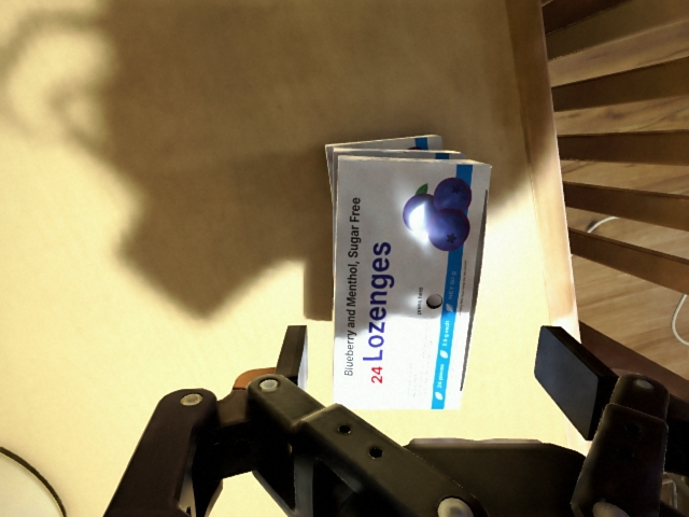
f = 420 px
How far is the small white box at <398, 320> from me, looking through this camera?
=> Approx. 193 mm
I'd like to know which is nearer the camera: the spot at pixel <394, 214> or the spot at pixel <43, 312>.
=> The spot at pixel <394, 214>
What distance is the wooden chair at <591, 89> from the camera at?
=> Approx. 343 mm
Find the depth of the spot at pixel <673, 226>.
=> Approx. 302 mm
